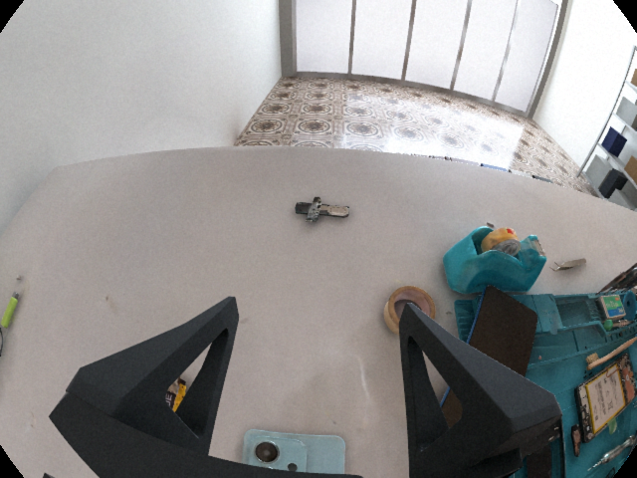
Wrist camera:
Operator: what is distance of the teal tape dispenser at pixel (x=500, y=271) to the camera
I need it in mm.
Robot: About 220 mm.
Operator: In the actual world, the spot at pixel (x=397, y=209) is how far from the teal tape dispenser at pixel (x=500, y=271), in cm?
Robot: About 15.1 cm.
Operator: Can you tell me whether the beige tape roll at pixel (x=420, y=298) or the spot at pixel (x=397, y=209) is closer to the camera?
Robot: The beige tape roll at pixel (x=420, y=298).
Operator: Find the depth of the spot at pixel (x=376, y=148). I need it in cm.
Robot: About 183.6 cm.
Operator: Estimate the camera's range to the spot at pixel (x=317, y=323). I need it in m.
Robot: About 0.229 m.
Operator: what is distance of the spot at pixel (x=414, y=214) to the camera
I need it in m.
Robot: About 0.320 m.
